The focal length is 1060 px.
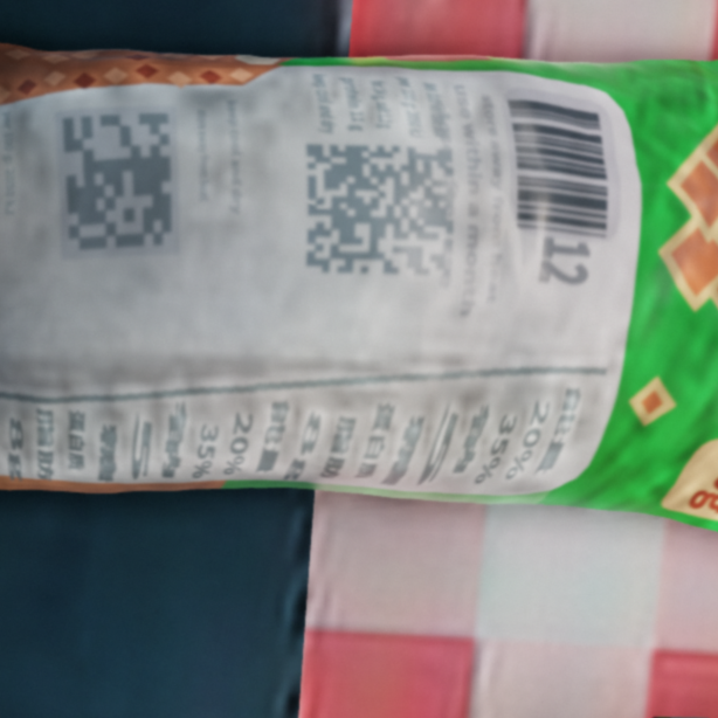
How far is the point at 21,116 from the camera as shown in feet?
0.71

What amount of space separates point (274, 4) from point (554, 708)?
17.4 cm

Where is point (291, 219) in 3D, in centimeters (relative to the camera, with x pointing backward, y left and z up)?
(-20.3, 1.3, 2.7)

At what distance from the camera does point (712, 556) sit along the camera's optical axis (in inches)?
9.72

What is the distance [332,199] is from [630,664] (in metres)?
0.13

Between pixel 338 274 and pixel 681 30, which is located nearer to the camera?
pixel 338 274

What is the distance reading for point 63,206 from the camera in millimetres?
212

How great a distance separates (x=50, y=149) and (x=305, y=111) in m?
0.05

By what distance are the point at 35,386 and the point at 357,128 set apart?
0.08 meters

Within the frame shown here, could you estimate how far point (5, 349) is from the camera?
0.718 feet

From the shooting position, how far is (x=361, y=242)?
0.20m

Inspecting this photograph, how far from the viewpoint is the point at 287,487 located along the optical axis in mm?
236

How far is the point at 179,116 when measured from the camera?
0.21m

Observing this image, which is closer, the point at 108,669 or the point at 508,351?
the point at 508,351

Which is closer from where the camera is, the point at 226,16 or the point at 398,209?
the point at 398,209

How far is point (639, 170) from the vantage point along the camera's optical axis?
0.21 m

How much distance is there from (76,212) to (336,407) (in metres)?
0.06

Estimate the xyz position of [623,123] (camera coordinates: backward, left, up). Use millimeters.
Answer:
(-214, -53, 47)

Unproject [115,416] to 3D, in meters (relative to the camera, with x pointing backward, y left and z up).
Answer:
(-0.217, 0.050, -0.012)

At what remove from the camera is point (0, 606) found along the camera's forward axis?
0.800 feet

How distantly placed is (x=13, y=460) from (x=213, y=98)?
88mm
